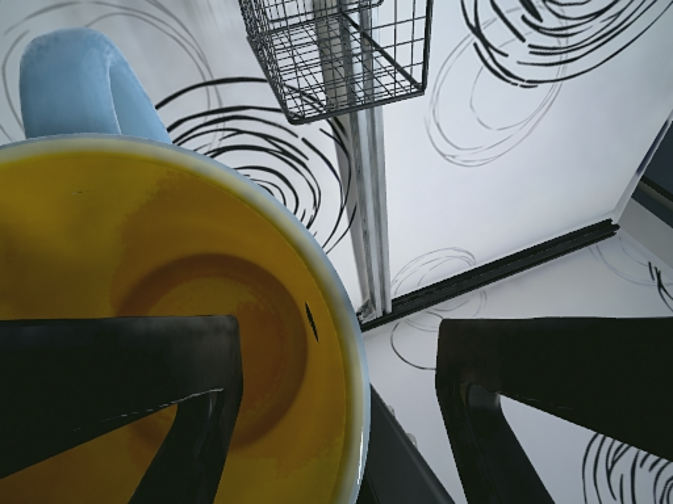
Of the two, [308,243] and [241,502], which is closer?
[308,243]

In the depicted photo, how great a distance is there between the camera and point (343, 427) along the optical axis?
63 millimetres

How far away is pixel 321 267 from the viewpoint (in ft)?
0.210

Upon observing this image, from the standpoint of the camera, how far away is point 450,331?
7.2cm

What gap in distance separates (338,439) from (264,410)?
0.342ft

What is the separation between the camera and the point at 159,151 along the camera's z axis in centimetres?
6.4

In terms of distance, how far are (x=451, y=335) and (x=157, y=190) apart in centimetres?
6.3

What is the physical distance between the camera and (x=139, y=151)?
6.3 centimetres

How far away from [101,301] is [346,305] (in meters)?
0.112

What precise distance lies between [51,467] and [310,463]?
0.072 m

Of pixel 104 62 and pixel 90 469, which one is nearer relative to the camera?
pixel 104 62

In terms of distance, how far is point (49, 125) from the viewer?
7.6 cm

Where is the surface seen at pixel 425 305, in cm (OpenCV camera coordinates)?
(17.1, 10.2, 77.4)

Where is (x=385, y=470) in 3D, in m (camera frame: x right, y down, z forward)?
(0.013, 0.056, 0.104)

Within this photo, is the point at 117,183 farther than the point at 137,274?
No

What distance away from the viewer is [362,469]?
61 millimetres

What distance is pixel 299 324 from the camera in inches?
6.50

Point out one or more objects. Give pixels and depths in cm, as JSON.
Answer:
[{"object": "black wire basket", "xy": [429, 16], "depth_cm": 21.6}]
